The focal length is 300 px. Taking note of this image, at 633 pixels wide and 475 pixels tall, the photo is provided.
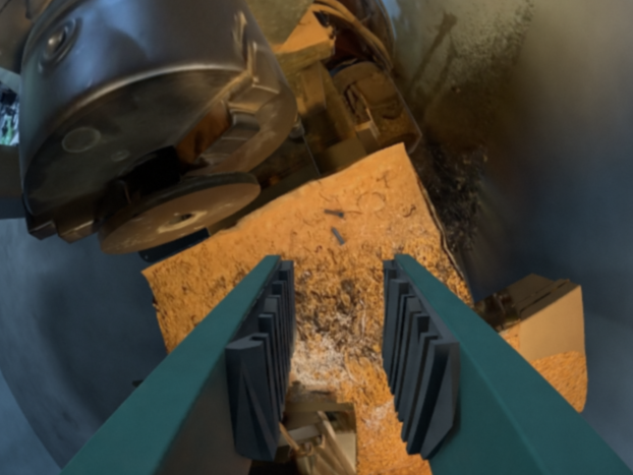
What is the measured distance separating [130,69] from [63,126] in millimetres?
43

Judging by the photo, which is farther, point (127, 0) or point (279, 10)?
point (279, 10)

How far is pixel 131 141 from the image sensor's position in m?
0.147

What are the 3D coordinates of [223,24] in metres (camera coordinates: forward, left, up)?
(0.140, 0.055, 0.126)

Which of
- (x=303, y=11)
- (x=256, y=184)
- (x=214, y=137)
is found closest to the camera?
(x=214, y=137)

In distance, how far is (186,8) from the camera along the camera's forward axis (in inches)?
4.91

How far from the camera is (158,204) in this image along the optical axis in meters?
0.150

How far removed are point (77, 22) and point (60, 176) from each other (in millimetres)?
94

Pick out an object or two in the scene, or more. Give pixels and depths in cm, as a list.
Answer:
- brown curved band (345,12): 50.1 cm

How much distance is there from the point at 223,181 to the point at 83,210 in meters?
0.112

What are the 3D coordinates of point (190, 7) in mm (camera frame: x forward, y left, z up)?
(127, 73, 134)

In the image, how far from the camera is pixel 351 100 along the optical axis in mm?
877

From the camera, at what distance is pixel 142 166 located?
0.593 feet

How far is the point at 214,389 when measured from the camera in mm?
29

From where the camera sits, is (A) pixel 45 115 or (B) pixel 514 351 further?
(A) pixel 45 115

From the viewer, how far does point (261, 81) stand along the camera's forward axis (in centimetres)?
14.7

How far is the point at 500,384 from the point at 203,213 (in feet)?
0.731

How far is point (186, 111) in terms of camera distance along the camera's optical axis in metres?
0.149
